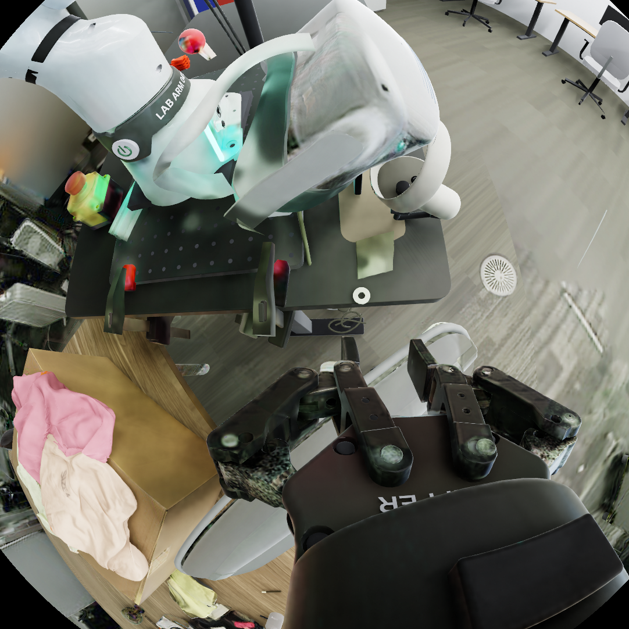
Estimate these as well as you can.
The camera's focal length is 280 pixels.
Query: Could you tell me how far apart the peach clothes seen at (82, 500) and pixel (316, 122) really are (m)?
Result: 0.574 m
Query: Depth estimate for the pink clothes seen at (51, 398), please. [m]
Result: 0.305 m
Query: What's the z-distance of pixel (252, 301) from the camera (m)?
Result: 0.329 m
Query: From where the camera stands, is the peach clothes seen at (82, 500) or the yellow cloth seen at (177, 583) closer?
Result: The peach clothes
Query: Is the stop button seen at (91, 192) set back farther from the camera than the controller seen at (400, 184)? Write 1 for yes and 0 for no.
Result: 1
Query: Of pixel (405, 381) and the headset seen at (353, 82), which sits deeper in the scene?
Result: Pixel (405, 381)
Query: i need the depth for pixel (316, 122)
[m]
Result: 0.137 m
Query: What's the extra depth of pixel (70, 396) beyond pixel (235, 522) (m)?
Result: 0.115 m
